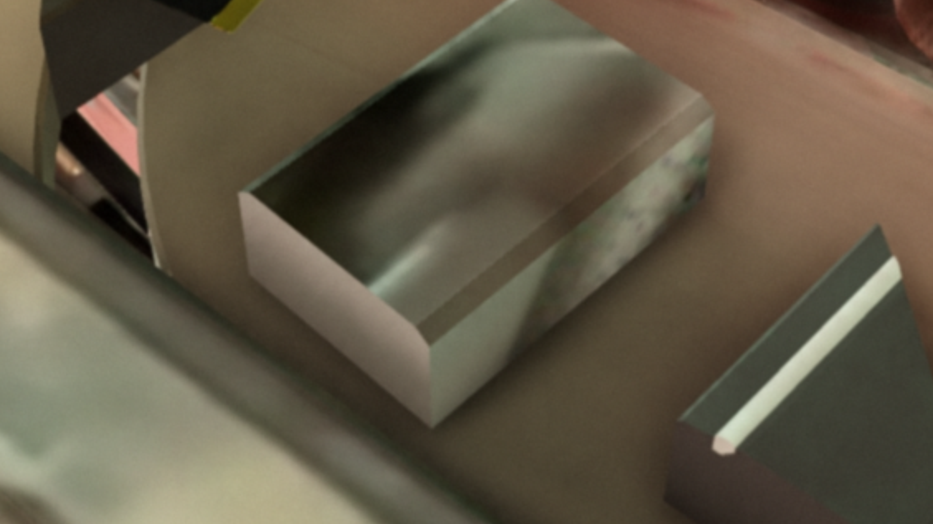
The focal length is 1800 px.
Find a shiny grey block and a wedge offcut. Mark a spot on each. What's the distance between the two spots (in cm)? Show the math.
Shiny grey block: pixel (347, 240), depth ≈ 20.8 cm
Wedge offcut: pixel (826, 397), depth ≈ 18.8 cm
Offset across the image ≈ 5.2 cm
Depth offset = 20.8 - 18.8 = 2.0 cm
Straight-line distance = √(offset across the image² + depth offset²) = √(5.2² + 2.0²) = 5.6 cm
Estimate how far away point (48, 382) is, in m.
0.196
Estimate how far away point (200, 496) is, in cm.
18.5
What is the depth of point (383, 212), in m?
0.211
